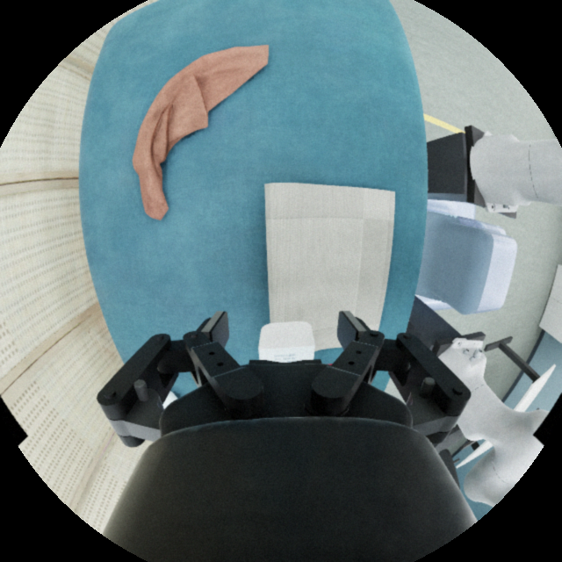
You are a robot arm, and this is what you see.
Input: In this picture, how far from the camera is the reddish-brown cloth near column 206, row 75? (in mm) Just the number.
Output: 220
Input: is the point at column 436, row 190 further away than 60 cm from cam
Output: Nope
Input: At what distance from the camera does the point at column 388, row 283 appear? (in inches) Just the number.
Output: 14.3
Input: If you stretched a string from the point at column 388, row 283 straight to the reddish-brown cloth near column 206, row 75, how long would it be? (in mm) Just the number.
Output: 491
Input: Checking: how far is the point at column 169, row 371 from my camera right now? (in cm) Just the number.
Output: 9.7
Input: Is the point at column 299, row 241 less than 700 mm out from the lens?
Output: Yep
